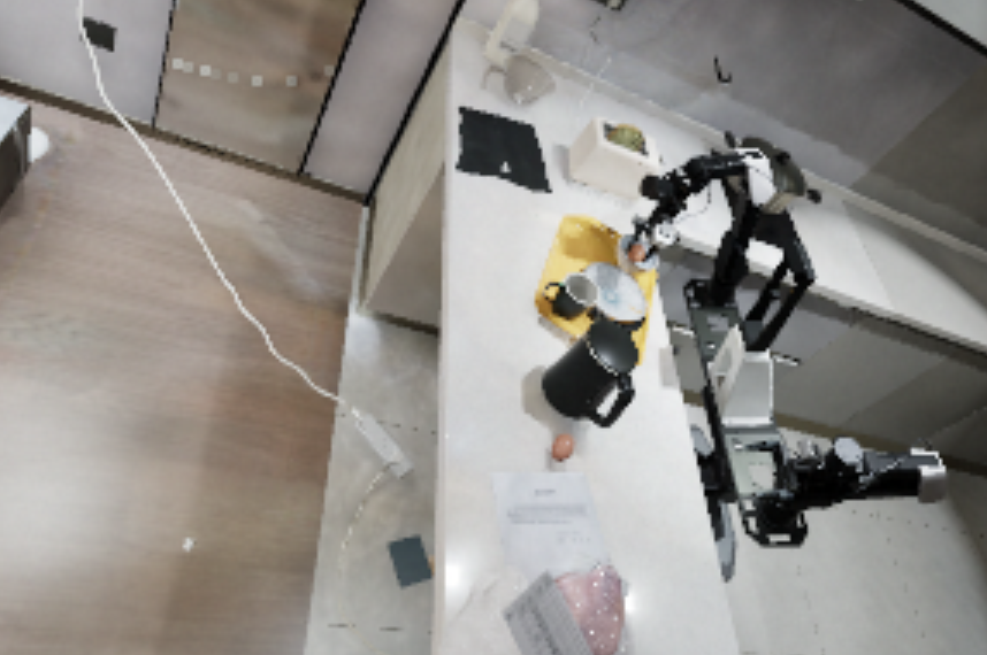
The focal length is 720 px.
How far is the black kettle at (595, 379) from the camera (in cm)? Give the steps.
True size ≈ 20.9 cm
Edges: (562, 413), (634, 341)
Size in pixels = √((634 − 562)² + (413 − 341)²) = 102 px
Distance = focal length × true size ÷ size in pixels = 720 × 20.9 ÷ 102 = 147.5 cm
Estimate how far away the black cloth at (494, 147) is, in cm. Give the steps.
True size ≈ 24.8 cm
Edges: (459, 138), (544, 161)
Size in pixels = √((544 − 459)² + (161 − 138)²) = 88 px
Distance = focal length × true size ÷ size in pixels = 720 × 24.8 ÷ 88 = 202.9 cm
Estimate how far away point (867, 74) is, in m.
2.457
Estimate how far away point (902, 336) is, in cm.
267.4
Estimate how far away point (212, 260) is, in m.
2.258
